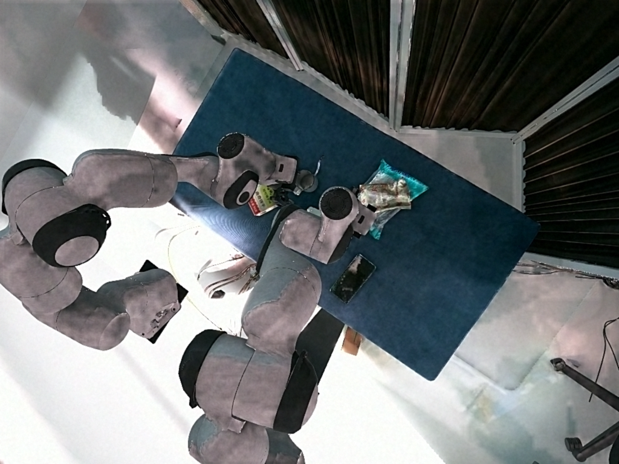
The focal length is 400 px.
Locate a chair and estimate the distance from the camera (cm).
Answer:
[576, 449], 181.3 cm

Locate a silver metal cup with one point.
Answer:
(309,183)

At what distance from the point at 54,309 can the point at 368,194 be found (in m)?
0.861

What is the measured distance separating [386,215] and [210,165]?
57.7 centimetres

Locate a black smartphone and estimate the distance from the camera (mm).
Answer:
[358, 264], 1316 mm

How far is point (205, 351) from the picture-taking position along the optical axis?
58.5 centimetres

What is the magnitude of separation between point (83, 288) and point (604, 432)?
2.167 metres

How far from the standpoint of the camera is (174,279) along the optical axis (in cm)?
122.6

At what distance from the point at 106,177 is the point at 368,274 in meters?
0.871

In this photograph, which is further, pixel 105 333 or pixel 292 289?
pixel 105 333

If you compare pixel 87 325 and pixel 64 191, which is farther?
pixel 87 325

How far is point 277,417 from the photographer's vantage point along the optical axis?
55.4cm

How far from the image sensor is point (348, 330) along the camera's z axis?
6.685 feet

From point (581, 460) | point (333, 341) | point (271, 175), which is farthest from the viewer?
point (581, 460)

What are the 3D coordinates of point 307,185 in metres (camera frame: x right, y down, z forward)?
(-0.007, -0.161, 1.357)

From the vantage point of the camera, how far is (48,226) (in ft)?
2.018

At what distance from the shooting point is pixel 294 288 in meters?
0.629

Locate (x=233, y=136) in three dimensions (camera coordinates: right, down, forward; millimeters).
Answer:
(-175, -220, 913)

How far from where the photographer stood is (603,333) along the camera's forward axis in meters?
1.851

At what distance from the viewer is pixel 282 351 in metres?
0.594
